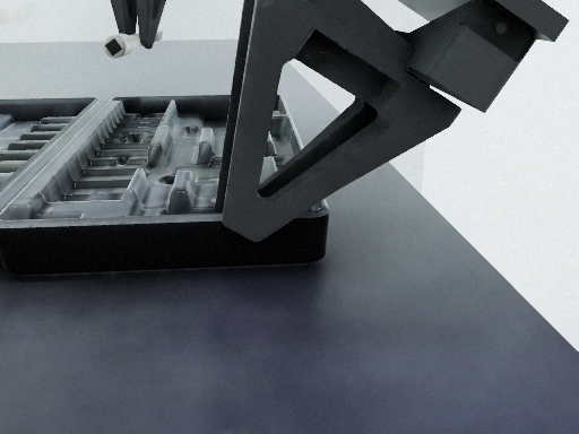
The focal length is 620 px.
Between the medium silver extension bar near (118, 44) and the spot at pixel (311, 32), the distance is 170 mm.
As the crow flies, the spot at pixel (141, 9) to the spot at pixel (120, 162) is 90 mm.
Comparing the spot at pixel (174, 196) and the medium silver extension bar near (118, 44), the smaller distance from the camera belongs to the spot at pixel (174, 196).
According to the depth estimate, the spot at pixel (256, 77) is 177 mm from the camera.
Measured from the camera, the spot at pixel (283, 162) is 300 mm away.
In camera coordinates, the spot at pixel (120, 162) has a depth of 310 mm.
